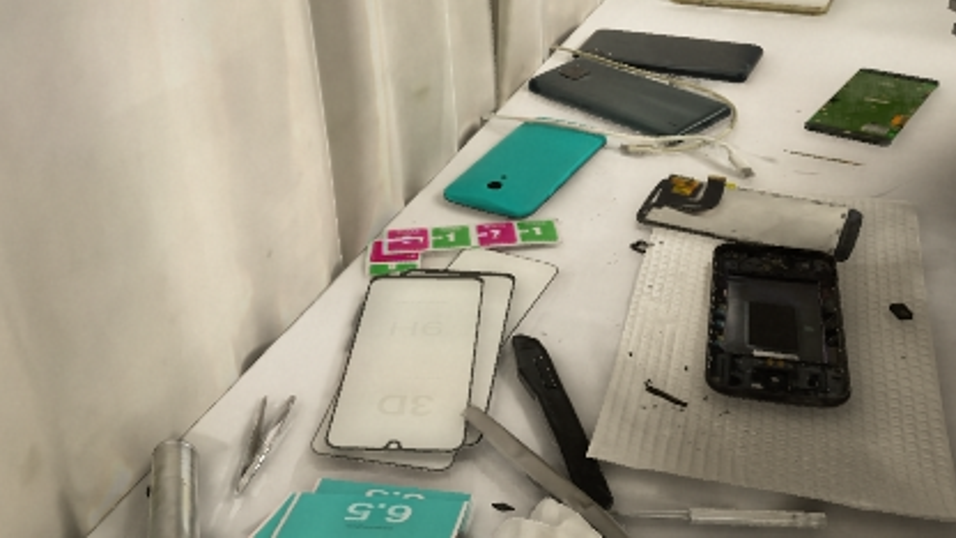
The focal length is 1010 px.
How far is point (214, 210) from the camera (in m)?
0.552
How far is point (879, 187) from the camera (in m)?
0.696
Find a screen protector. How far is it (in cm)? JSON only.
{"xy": [407, 460], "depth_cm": 49.3}
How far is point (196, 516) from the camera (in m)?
0.461
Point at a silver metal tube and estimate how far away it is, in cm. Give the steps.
Location: (175, 509)
Edges: (147, 488), (199, 488)
Apparent size = 199 - 147 = 52 px
Real size ~ 2.4 cm
Distance = focal length * real size / apparent size = 1010 * 2.4 / 52 = 46.6 cm
